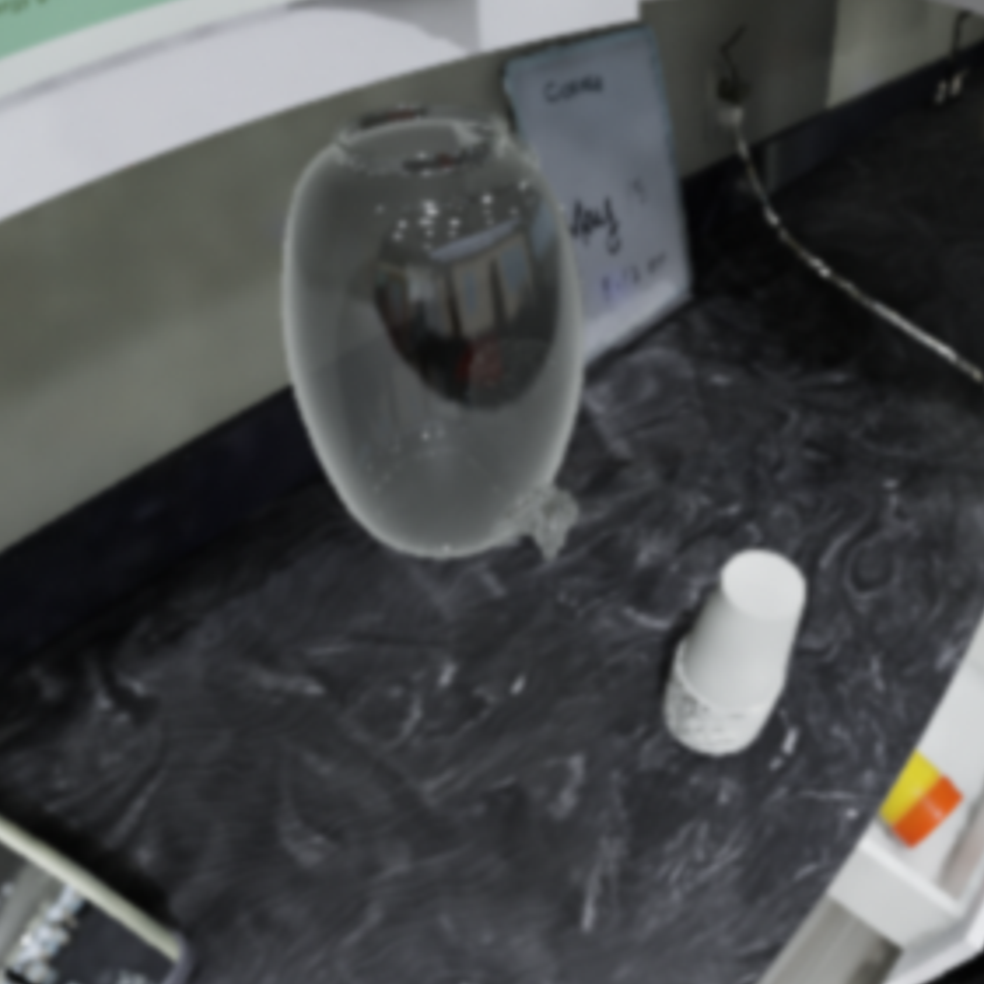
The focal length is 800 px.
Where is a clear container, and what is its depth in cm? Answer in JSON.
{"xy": [474, 365], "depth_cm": 51.9}
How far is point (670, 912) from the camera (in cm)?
44.1
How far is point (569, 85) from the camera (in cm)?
77.2
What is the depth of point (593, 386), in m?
0.862
